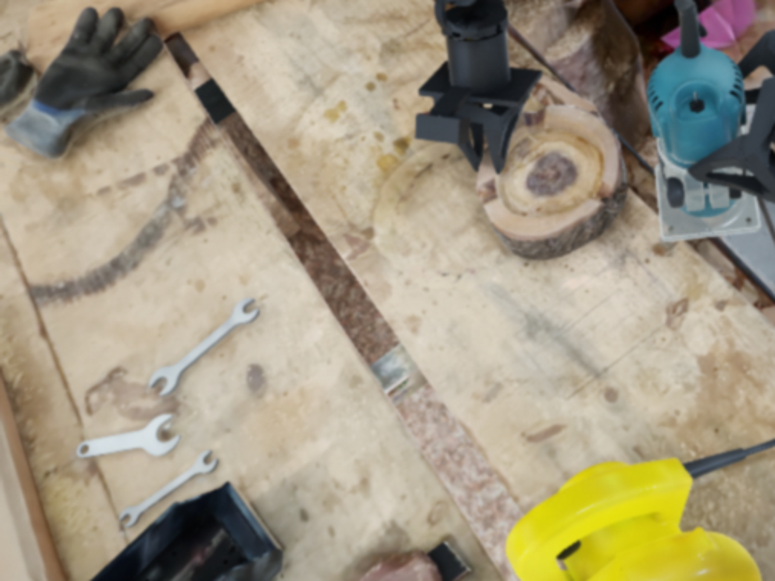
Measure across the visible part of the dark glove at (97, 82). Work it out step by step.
Real span ≈ 21.3 cm
Edge pixels: (47, 158), (138, 21)
Apparent span = √((138 − 47)² + (158 − 21)²) = 164 px
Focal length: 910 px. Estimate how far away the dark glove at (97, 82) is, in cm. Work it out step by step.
Depth = focal length × real span / apparent span = 910 × 21.3 / 164 = 118.2 cm
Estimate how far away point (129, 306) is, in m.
1.026
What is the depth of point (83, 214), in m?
1.112
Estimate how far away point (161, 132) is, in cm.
114.8
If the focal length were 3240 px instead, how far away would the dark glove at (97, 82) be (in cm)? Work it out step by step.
Depth = focal length × real span / apparent span = 3240 × 21.3 / 164 = 420.8 cm
